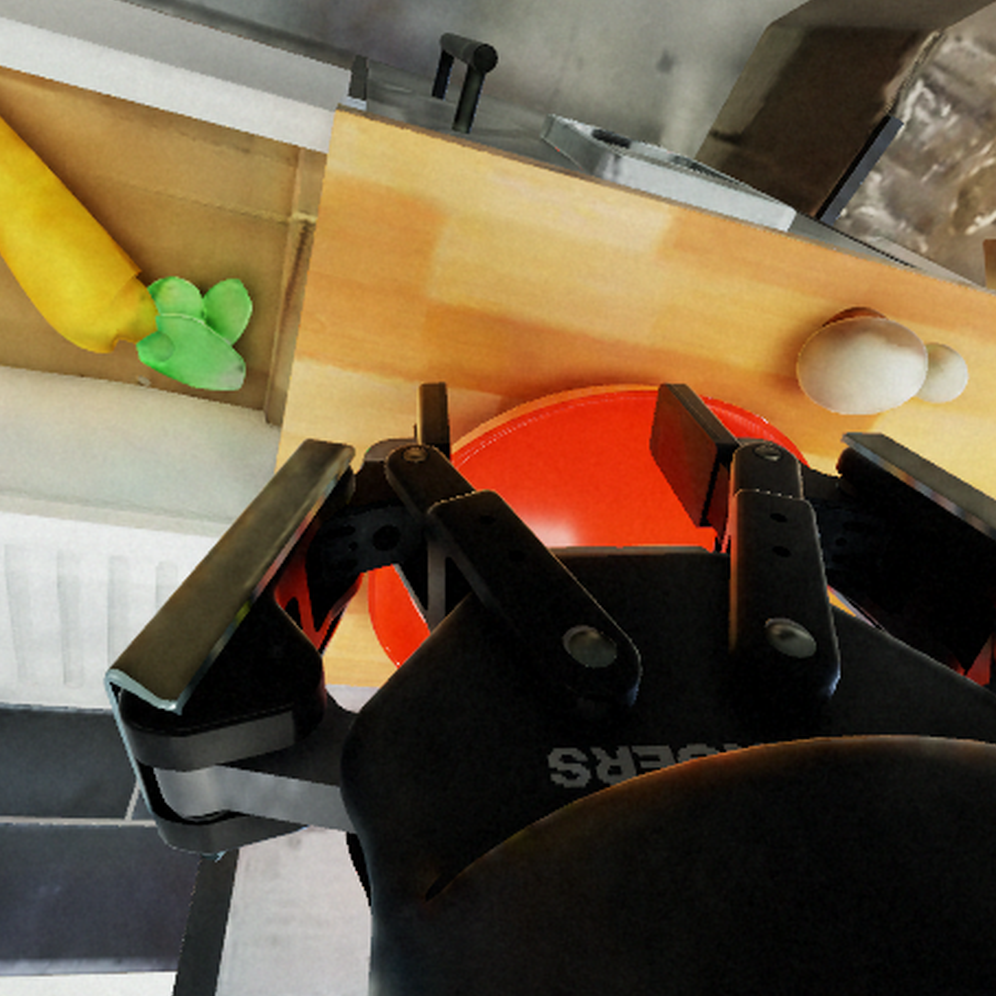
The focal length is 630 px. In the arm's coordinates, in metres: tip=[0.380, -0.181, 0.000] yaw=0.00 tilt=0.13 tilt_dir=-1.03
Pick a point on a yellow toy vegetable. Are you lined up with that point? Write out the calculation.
Yellow toy vegetable: pixel (60, 235)
Going straight down, the gripper lands at: (518, 337)
Gap right in the picture ≈ -0.167 m
Gap up in the picture ≈ 0.020 m
Picture right, in the arm's axes = (cos(yaw), sin(yaw)) = (cos(0.00), sin(0.00)) = (1.000, 0.000)
Picture up, in the arm's axes = (-sin(yaw), cos(yaw)) = (0.000, 1.000)
Move = gap right × picture right + gap up × picture up = -0.167 × (1.000, 0.000) + 0.020 × (0.000, 1.000) = (-0.167, 0.020) m
Target = tip + move = (0.380, -0.181) + (-0.167, 0.020) = (0.213, -0.161) m
Length of the move = √((-0.167)² + 0.020²) = 0.168 m
Lined up (within 0.02 m)? 0.168 ≥ 0.02, so no
